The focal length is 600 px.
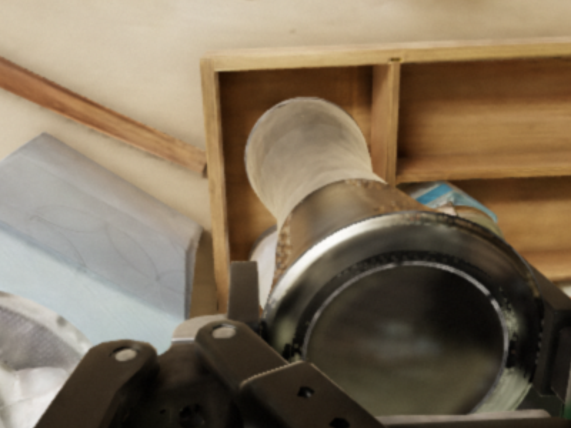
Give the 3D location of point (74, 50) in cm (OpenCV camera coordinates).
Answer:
(-12.0, -9.2, 34.2)

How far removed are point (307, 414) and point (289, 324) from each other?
4.3cm

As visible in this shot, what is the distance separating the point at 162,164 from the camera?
36.6cm

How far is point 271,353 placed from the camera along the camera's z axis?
10.7 cm

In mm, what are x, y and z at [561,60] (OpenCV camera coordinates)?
(157, -86, 356)

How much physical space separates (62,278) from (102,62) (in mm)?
151

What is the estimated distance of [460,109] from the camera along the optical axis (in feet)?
1.18

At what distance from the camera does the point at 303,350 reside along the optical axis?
0.13 meters

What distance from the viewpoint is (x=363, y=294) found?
0.13 m

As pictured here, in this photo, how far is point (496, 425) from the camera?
0.09m

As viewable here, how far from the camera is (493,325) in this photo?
130 mm

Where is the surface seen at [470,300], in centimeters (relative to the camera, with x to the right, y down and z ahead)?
(3.9, 1.9, 12.8)

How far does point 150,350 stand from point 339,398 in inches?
1.57

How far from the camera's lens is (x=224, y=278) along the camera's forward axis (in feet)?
1.10

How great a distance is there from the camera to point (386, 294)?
126mm
